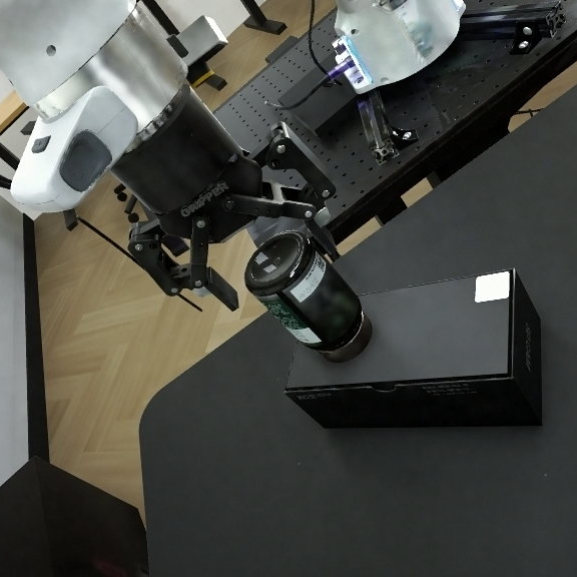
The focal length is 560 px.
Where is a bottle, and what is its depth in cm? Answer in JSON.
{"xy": [301, 289], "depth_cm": 42.6}
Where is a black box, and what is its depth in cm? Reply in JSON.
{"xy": [472, 409], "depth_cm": 44.6}
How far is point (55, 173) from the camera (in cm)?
29.7
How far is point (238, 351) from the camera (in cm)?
71.3
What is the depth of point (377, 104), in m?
0.80
